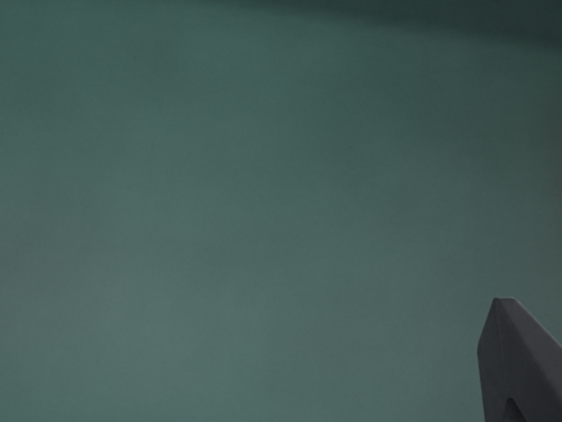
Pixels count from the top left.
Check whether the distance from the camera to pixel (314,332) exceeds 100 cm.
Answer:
No
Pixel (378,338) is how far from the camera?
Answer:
~75 cm
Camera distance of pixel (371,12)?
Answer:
~85 cm
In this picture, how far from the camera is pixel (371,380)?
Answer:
~74 cm
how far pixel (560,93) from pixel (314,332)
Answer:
~35 cm
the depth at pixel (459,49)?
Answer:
~84 cm
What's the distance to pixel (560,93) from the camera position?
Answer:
~82 cm
